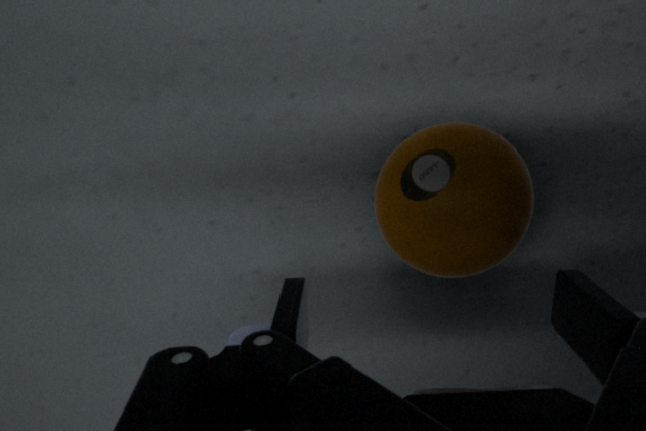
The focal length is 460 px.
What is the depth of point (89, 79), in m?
0.186
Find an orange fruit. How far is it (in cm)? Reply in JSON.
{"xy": [474, 195], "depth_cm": 15.5}
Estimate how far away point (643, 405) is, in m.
0.080
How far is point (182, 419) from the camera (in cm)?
9.1
